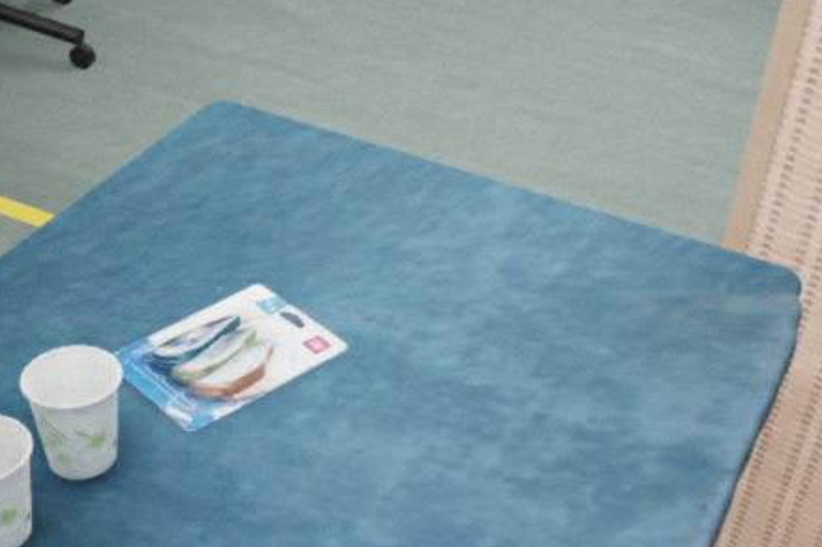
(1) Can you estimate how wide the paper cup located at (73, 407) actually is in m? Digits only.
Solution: 0.059
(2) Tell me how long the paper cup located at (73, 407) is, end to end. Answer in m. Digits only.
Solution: 0.100
